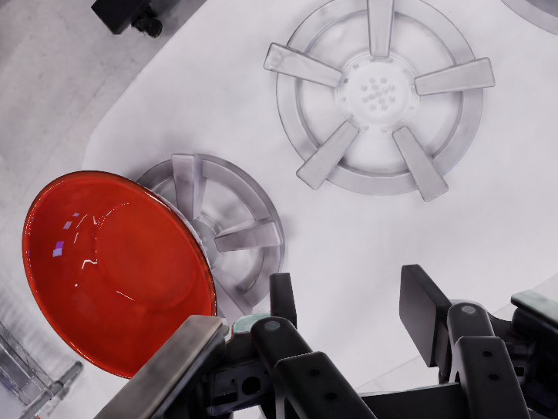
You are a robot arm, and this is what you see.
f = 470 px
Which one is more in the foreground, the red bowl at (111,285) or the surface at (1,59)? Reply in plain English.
Out of the red bowl at (111,285) and the surface at (1,59), closest to the camera is the red bowl at (111,285).

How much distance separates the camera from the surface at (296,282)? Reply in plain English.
The scene depth at the surface at (296,282) is 34.9 cm.

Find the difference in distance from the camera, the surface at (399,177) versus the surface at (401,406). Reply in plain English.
The camera's distance to the surface at (399,177) is greater than its distance to the surface at (401,406) by 20.3 cm.

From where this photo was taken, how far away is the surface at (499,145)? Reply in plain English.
The picture puts the surface at (499,145) at a depth of 28.0 cm.

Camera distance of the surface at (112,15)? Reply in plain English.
From the viewpoint of this photo, the surface at (112,15) is 68.5 cm away.

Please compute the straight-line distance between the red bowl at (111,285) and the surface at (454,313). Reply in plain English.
Straight-line distance, the red bowl at (111,285) to the surface at (454,313): 30.2 cm.

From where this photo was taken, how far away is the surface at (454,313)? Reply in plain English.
The camera sees the surface at (454,313) at a depth of 12.4 cm.

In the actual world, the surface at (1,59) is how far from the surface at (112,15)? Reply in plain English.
The vector from the surface at (1,59) to the surface at (112,15) has a length of 37.4 cm.

